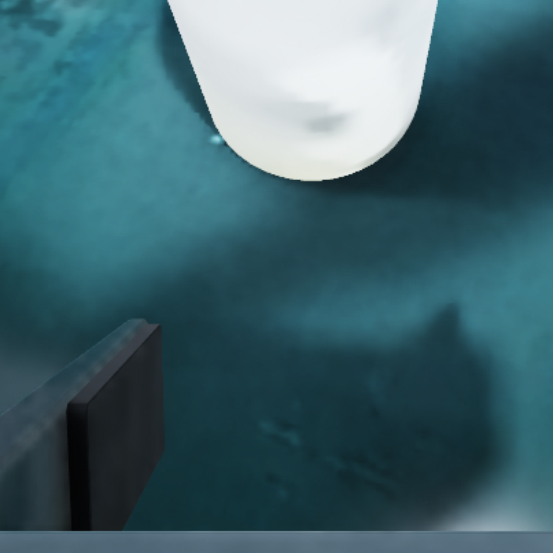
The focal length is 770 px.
Horizontal alignment with the spot at pixel [456, 202] requires moving which way, left or right?
A. right
B. left
-> A
Horizontal alignment with the spot at pixel [409, 412] requires moving which way, left or right?
A. right
B. left
-> A
Along the gripper's pointing direction, would the spot at pixel [456, 202] lie beyond a 0.07 metres advance?
A. Yes
B. No
-> A
Looking at this photo, what's the depth of the spot at pixel [409, 412]?
A. 0.245 metres
B. 0.360 metres
C. 0.114 metres
D. 0.167 metres
-> A
